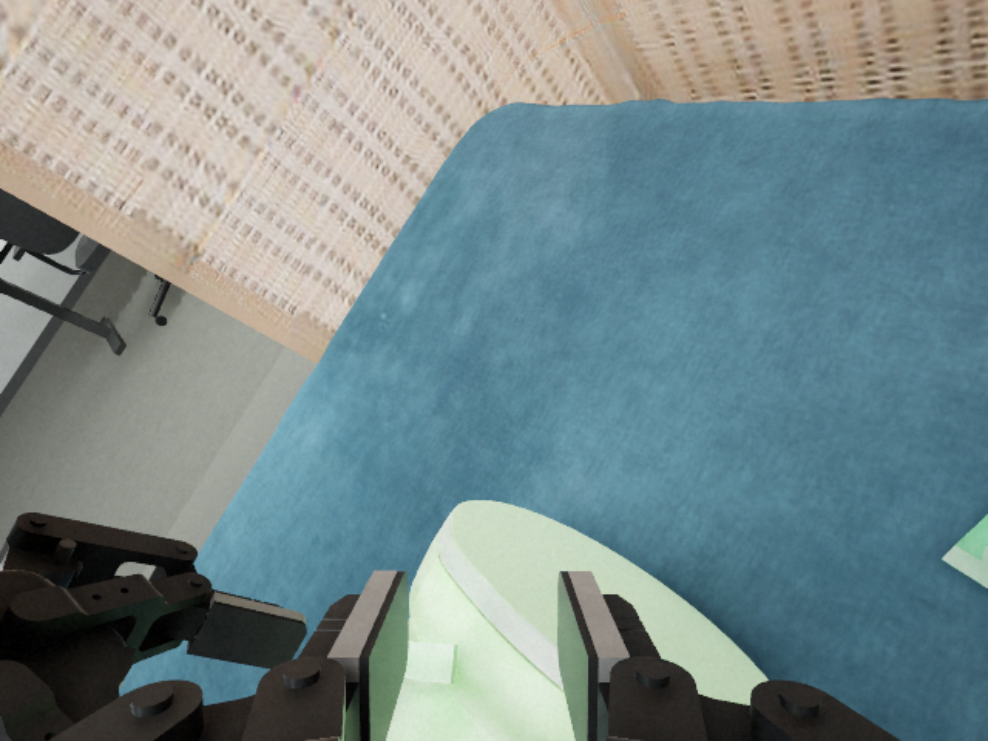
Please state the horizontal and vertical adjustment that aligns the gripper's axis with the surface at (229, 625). 9.4 centimetres to the left / 4.7 centimetres down
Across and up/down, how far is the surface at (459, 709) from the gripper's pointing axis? 0.8 centimetres to the left / 5.6 centimetres down
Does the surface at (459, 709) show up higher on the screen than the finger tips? no
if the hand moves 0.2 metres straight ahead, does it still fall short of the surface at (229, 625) no
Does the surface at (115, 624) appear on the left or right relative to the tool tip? left
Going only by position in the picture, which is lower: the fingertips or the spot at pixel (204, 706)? the spot at pixel (204, 706)
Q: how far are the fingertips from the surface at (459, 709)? about 8.0 centimetres
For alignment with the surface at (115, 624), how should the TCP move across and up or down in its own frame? 12.1 centimetres to the left / 3.4 centimetres down
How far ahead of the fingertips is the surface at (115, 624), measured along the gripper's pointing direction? about 6.9 centimetres
